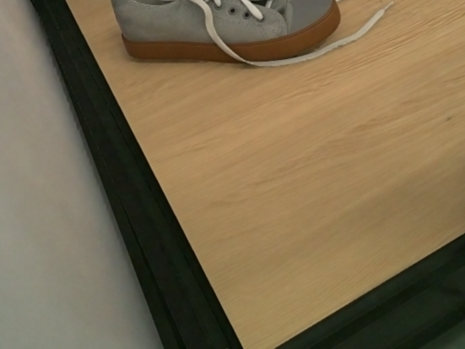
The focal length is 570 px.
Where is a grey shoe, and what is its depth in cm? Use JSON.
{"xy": [243, 18], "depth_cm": 61.2}
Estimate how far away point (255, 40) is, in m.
0.606
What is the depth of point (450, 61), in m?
0.562
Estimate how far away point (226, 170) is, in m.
0.524
